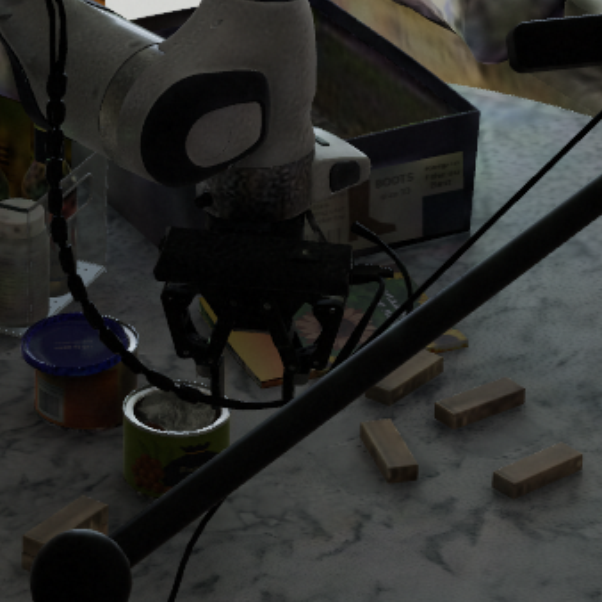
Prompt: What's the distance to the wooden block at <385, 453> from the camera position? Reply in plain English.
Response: About 326 centimetres.

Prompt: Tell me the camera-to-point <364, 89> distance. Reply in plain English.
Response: 376 centimetres or so.

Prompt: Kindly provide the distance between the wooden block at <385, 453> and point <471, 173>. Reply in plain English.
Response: Best guess: 43 centimetres.

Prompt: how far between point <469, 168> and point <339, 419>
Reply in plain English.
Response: I get 36 centimetres.

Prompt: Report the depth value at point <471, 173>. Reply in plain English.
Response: Maybe 361 centimetres.

